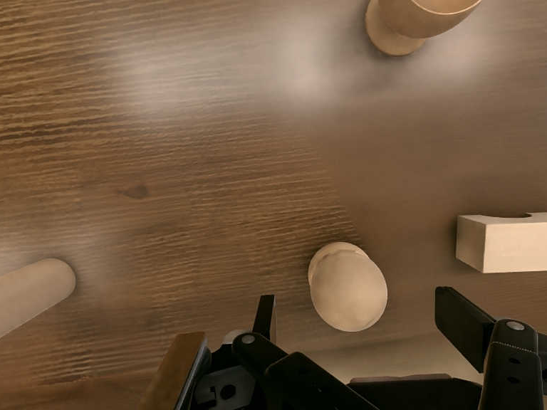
### Pixel [214, 144] and the wooden arch block at [506, 239]: distance?
A) 0.183m
B) 0.087m
C) 0.041m
A)

### Which one is less deep in the scene, the wooden arch block at [506, 239] or pixel [284, 395]?
A) pixel [284, 395]
B) the wooden arch block at [506, 239]
A)

### I'd like the distance from the camera to pixel [214, 144].
A) 0.278m
B) 0.091m
C) 0.132m
D) 0.192m
D)

